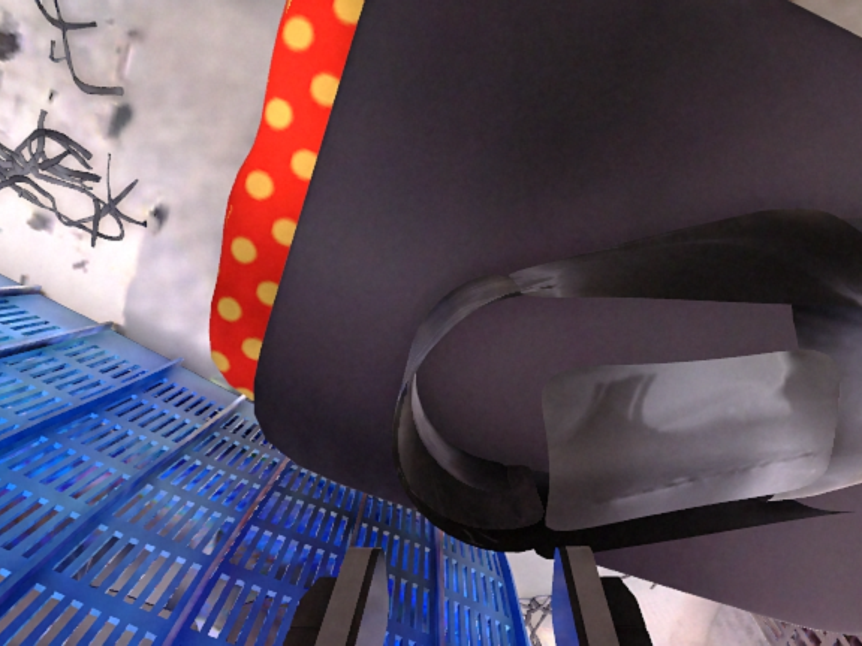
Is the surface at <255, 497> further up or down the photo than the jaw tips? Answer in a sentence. The surface at <255, 497> is further up in the photo.
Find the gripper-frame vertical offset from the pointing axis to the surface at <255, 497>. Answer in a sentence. The gripper's vertical error to the surface at <255, 497>, expressed in its own frame, is 13.4 centimeters down.
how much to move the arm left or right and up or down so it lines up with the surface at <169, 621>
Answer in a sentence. Move 13.1 centimeters to the left and 10.8 centimeters down.
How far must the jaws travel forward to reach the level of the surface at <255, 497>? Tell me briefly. Around 18.0 centimeters forward.
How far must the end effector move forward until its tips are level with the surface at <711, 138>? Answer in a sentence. That'd be 13.6 centimeters.
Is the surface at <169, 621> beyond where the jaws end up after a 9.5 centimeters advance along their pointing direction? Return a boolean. False
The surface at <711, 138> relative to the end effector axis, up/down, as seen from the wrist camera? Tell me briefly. 8.5 centimeters up.
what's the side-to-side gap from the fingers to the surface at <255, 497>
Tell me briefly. 14.2 centimeters to the left, approximately.
